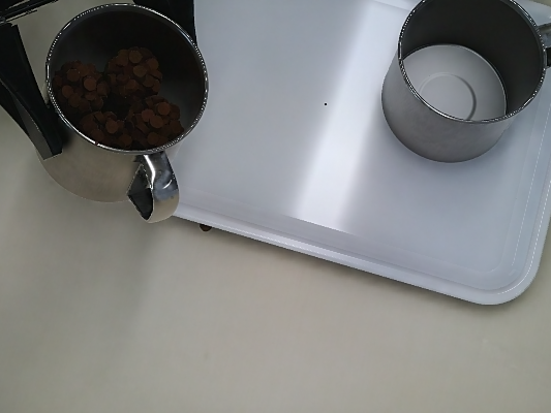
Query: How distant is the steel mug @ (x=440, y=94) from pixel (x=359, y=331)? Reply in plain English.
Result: Between pixel (x=359, y=331) and the steel mug @ (x=440, y=94), the distance is 6.1 inches.
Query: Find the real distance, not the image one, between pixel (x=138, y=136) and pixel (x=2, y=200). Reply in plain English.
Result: The vector from pixel (x=138, y=136) to pixel (x=2, y=200) has a length of 5.2 inches.
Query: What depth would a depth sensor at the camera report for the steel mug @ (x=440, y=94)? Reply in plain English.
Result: The camera is separated from the steel mug @ (x=440, y=94) by 38.6 inches.
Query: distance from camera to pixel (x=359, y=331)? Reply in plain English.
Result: The depth of pixel (x=359, y=331) is 36.9 inches.
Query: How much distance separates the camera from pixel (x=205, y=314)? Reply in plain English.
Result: Pixel (x=205, y=314) sits 36.7 inches from the camera.
